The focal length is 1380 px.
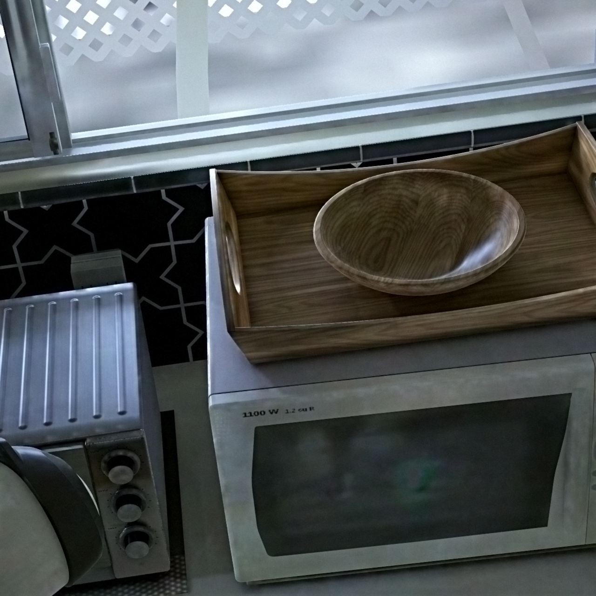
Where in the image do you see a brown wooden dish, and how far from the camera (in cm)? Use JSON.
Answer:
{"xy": [436, 234], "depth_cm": 171.0}

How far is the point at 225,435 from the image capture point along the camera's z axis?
5.009ft

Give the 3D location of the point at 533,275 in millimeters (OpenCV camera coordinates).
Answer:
(280, -26, 1639)

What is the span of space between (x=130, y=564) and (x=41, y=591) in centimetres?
69.1

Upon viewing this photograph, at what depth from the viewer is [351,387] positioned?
59.56 inches

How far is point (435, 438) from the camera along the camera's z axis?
1548 millimetres

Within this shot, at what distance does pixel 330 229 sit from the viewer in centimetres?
167.6

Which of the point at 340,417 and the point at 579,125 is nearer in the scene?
the point at 340,417

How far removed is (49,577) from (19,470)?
80 millimetres

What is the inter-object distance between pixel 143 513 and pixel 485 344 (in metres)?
0.45

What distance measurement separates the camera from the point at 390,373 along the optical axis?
152.6cm

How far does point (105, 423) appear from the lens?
1574mm

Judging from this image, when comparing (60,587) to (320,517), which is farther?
(320,517)

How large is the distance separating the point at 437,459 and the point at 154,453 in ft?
1.18

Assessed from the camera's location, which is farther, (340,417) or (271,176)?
(271,176)

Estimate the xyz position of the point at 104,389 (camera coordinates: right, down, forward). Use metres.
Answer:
(-0.229, 0.108, 1.626)

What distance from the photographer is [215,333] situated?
63.56 inches

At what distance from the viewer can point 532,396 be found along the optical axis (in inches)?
60.01
